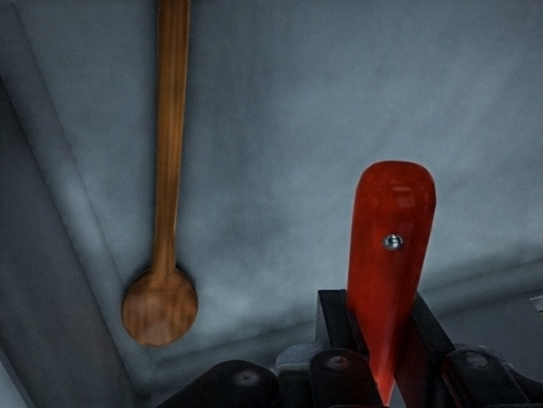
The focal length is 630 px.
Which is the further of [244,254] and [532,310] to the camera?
[532,310]

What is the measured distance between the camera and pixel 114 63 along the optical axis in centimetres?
28.6

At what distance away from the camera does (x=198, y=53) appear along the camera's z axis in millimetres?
291

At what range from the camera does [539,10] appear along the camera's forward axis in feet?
1.028

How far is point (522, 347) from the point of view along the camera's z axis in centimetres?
36.8

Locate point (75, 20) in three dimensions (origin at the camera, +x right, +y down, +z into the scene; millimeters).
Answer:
(-85, -79, 273)

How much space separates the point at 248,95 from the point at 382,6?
76 mm

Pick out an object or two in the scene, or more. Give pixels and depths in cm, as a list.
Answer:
- knife [406,202]: 12.8 cm
- brown wooden spoon [165,315]: 36.1 cm

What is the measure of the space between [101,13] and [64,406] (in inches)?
6.55

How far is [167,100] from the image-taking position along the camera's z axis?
289 millimetres

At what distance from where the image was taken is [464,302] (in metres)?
0.398

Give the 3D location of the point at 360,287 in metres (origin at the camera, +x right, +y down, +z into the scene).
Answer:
(0.021, 0.019, 0.145)

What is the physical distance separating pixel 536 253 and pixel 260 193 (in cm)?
18.9

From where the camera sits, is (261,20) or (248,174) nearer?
(261,20)

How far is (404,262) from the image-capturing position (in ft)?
0.453

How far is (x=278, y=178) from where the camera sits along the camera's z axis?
0.334 metres

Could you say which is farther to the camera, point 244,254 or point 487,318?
point 487,318

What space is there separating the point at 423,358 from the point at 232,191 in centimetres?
20.6
